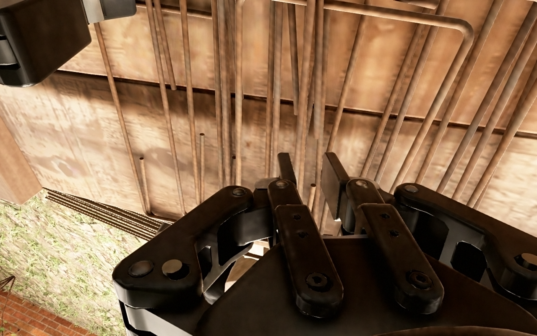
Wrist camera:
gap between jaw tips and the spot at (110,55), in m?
0.175 meters

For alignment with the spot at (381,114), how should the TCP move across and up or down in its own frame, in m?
0.051 meters to the right and 0.023 meters up

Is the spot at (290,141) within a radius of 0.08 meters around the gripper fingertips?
yes

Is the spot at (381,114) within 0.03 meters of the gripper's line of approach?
no

